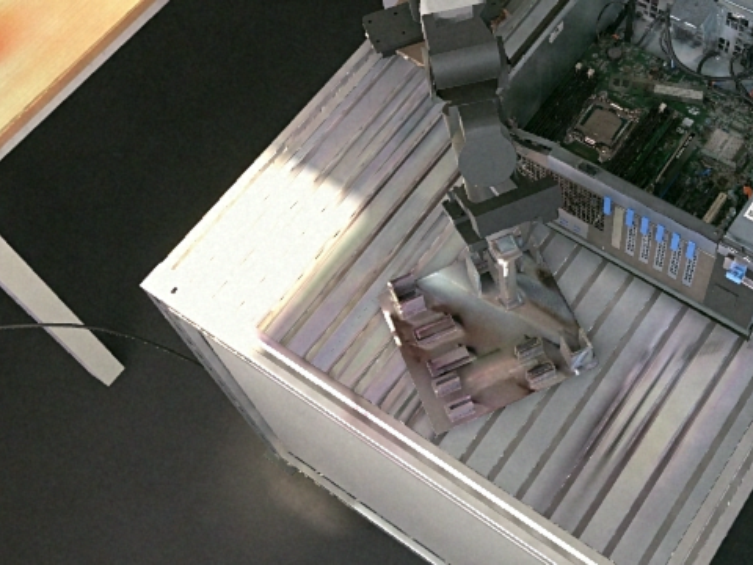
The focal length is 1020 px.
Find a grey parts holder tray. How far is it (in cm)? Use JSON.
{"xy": [480, 341], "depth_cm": 129.0}
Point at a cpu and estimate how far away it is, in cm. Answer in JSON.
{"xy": [603, 124], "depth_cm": 140.0}
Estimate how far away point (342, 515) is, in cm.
202.1
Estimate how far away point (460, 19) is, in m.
1.01
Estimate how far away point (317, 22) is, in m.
2.64
